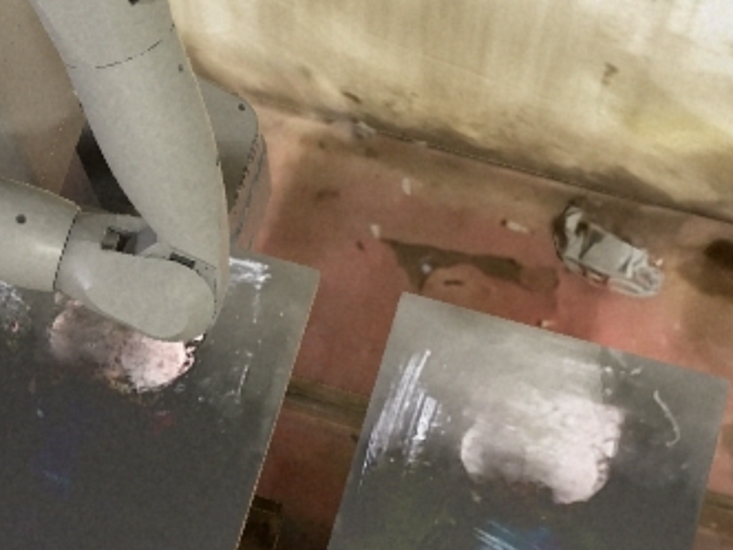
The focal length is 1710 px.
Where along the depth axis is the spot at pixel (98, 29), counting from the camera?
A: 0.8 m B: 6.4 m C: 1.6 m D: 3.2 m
C
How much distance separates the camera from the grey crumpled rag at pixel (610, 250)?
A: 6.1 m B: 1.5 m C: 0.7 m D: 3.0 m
D
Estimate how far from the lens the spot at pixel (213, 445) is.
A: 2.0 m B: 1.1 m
A
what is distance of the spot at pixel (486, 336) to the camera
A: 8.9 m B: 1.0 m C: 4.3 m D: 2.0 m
D
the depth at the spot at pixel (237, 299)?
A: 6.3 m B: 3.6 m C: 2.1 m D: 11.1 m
C
